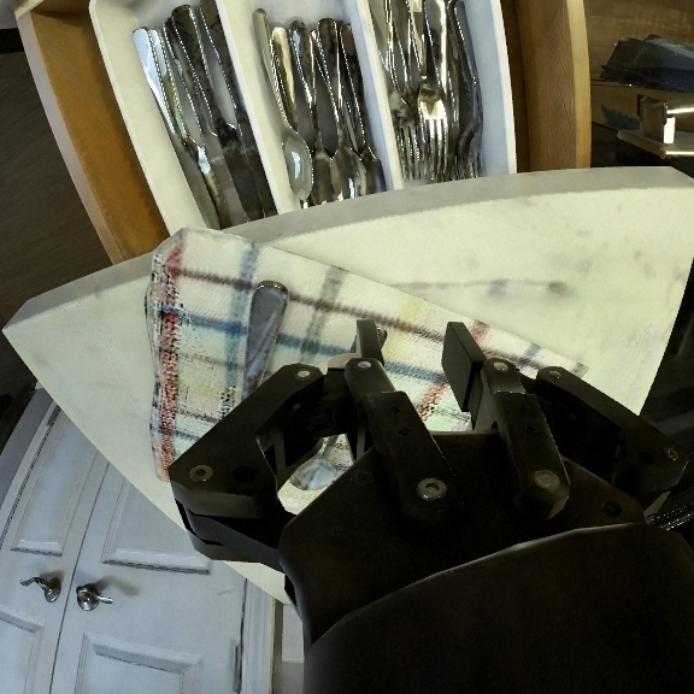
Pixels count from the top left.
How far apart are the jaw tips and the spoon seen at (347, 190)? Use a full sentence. Measured from the fingertips, the spoon seen at (347, 190) is 19.9 cm away.
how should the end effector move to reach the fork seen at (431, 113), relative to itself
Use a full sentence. Relative to the jaws and in their own frame, the fork seen at (431, 113) is 4.1 cm to the right, 11.1 cm up and 16.6 cm forward.
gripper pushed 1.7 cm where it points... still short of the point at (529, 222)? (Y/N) Y
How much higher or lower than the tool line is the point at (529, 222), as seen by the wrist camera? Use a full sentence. In the gripper's frame, the point at (529, 222) sits relative to its pointing line, up or down, at 4.7 cm up.
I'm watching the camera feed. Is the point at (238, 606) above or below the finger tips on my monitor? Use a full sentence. In the 2D image, the point at (238, 606) is below the finger tips.
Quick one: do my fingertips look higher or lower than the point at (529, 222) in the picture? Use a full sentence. The fingertips are lower in the picture.
